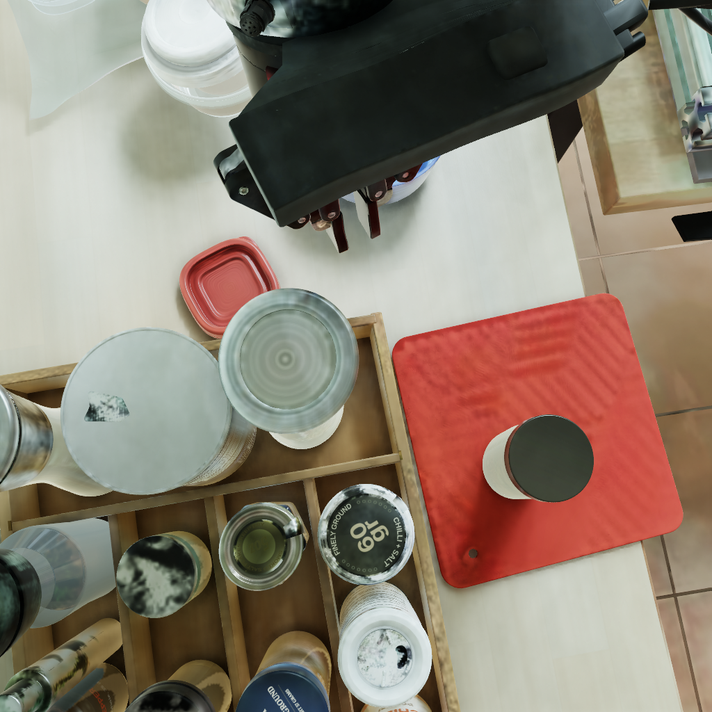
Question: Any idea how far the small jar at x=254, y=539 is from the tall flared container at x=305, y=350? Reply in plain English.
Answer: distance from the small jar at x=254, y=539 to the tall flared container at x=305, y=350 is roughly 14.8 centimeters

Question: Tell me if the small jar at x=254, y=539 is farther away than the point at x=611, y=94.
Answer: no

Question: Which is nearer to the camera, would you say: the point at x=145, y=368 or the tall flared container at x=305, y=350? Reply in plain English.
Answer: For the point at x=145, y=368 versus the tall flared container at x=305, y=350, closer to the camera is the tall flared container at x=305, y=350.

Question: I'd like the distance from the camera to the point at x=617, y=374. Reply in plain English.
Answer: The point at x=617, y=374 has a depth from the camera of 50.5 centimeters.

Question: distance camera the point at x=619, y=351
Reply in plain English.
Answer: Seen from the camera, the point at x=619, y=351 lies at a depth of 50.8 centimeters.

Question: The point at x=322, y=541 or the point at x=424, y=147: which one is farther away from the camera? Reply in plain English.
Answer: In terms of distance to the camera, between the point at x=322, y=541 and the point at x=424, y=147 the larger belongs to the point at x=322, y=541.

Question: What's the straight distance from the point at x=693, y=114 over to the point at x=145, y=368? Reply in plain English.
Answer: Between the point at x=693, y=114 and the point at x=145, y=368, the distance is 49.8 centimeters.

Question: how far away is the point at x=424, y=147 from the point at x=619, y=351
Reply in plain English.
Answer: The vector from the point at x=619, y=351 to the point at x=424, y=147 has a length of 32.5 centimeters.

